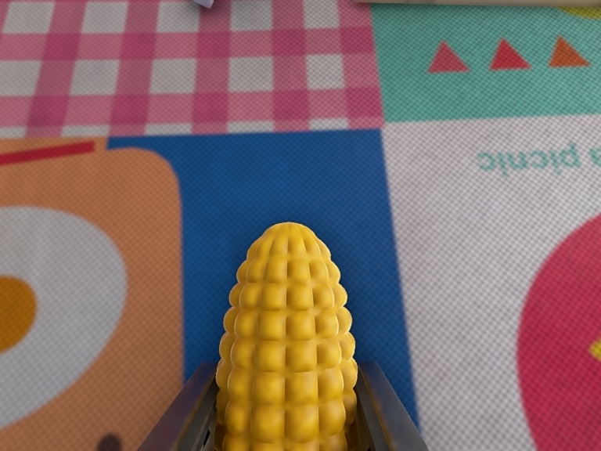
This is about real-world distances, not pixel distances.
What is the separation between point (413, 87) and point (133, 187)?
10.8 centimetres

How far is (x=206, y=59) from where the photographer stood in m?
0.116

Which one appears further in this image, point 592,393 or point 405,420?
point 592,393

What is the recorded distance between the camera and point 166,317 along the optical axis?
0.295 ft

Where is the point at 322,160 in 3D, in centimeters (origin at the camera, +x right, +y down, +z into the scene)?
(0.8, -2.3, 10.4)

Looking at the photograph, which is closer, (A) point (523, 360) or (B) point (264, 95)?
(A) point (523, 360)

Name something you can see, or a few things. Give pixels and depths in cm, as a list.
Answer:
- yellow toy corn cob [301,398]: 4.6 cm

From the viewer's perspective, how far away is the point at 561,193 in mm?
99

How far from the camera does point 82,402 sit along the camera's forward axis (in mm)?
83

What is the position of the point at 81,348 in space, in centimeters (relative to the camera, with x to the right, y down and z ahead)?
(-6.5, 3.6, 8.7)

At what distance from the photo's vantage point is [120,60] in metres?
0.115

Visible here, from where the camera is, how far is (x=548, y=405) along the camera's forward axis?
8.2 cm

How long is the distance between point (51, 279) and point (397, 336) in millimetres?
108

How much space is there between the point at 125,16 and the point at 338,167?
4.25 inches

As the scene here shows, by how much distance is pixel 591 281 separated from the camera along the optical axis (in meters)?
0.091

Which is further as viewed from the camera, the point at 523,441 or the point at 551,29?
the point at 551,29

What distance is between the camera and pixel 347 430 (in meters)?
0.050

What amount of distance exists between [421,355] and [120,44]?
0.511ft
